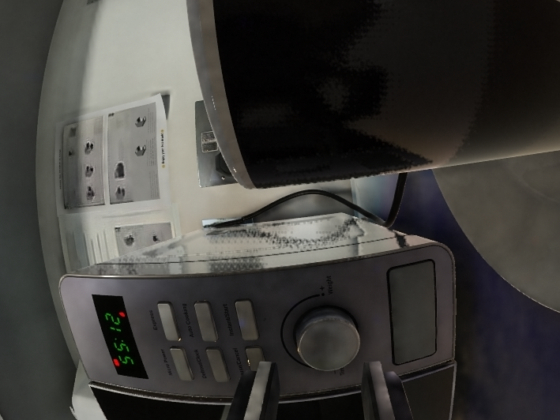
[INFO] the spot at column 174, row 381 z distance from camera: 14.3cm.
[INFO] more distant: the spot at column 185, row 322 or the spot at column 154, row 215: The spot at column 154, row 215.
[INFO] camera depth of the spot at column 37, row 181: 47.9cm.
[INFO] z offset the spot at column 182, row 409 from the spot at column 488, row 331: 2.4cm.
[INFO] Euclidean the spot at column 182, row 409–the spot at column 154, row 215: 37.1cm.
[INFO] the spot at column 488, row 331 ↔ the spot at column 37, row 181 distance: 75.8cm.
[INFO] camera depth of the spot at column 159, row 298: 14.0cm.
